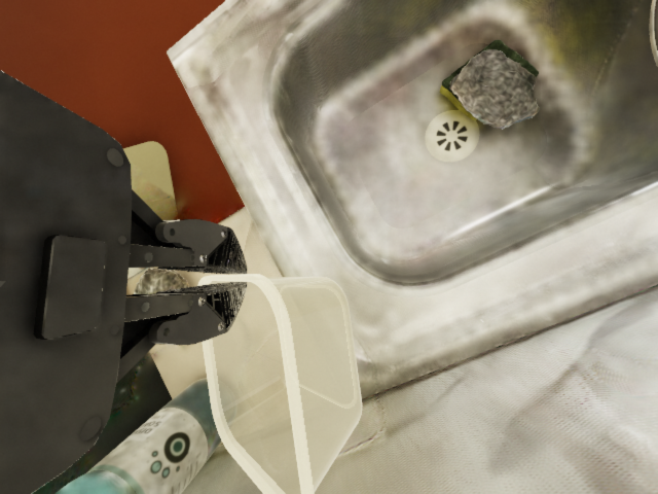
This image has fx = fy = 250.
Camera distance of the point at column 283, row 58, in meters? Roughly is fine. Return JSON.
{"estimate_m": 0.30}
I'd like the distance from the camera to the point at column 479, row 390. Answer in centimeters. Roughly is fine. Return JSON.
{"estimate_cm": 21}
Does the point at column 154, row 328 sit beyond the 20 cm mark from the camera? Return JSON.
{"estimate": false}
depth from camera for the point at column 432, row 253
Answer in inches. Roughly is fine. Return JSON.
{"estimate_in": 15}
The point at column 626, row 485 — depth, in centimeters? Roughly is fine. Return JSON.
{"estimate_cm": 12}
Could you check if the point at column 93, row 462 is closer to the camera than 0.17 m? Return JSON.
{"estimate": false}
